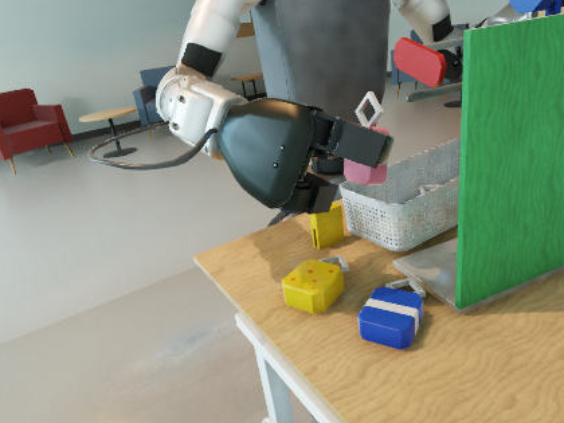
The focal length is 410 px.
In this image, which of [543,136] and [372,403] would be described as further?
[543,136]

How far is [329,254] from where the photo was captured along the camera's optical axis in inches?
18.45

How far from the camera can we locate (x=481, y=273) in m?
0.34

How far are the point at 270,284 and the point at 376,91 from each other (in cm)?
40.7

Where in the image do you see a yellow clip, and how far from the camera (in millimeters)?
(331, 234), 481 millimeters

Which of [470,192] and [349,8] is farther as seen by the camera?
[349,8]

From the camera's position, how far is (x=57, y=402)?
4.472 feet

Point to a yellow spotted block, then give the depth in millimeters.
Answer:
(308, 294), 367 millimeters

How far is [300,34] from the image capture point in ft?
1.93

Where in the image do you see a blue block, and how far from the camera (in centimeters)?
(376, 322), 32.3 centimeters

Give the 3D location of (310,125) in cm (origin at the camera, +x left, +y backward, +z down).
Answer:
(-2.2, -30.8, -6.4)

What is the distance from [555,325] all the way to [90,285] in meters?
2.08

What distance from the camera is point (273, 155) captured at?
321 millimetres

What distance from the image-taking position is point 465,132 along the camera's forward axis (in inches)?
11.26

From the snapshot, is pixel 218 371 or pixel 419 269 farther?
pixel 218 371

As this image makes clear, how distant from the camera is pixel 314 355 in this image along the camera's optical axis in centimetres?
32.9

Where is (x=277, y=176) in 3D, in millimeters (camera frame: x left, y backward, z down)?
(4, -320, -27)

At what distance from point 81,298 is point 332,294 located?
186.3 cm

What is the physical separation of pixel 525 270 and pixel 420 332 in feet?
0.37

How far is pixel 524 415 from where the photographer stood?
0.842 feet
